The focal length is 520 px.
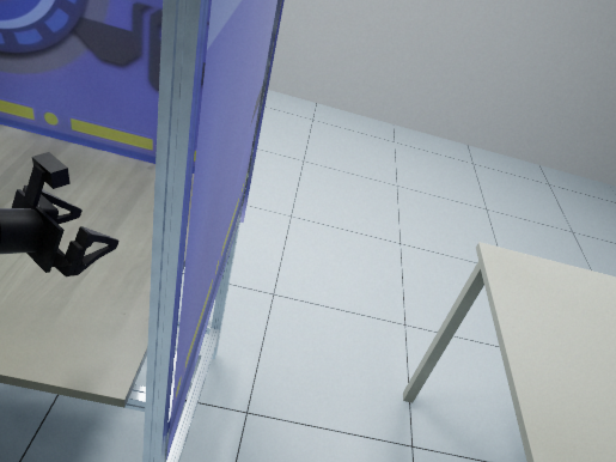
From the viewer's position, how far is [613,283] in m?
1.544

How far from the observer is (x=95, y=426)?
5.323 feet

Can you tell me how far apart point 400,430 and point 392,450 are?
9.3 centimetres

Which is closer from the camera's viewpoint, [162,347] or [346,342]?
[162,347]

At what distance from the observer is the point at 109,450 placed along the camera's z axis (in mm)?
1572

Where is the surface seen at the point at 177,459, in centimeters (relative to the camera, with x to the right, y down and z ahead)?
(-36.0, 63.2, 142.5)

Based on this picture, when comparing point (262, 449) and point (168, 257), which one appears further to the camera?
point (262, 449)

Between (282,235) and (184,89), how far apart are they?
6.826 ft

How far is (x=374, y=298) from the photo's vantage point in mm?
2378

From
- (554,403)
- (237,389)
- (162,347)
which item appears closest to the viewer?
(162,347)

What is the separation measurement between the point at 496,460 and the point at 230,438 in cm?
97.2

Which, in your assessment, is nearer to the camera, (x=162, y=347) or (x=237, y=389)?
(x=162, y=347)

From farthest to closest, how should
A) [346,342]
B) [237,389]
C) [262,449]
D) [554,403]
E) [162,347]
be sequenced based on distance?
[346,342] → [237,389] → [262,449] → [554,403] → [162,347]

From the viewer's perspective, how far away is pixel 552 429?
41.24 inches

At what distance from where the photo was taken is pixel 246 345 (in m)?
2.003

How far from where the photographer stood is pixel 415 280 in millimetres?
2549

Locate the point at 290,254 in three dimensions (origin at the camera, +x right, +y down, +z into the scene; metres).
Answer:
(-0.084, 0.115, 2.493)

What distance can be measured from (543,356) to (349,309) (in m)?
1.135

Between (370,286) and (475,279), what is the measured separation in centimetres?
90.7

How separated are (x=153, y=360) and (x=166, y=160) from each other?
1.133ft

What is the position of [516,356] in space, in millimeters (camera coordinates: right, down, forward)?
(495, 297, 1198)

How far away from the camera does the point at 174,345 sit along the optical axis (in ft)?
2.569

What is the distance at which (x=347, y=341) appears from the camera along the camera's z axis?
213.0 cm
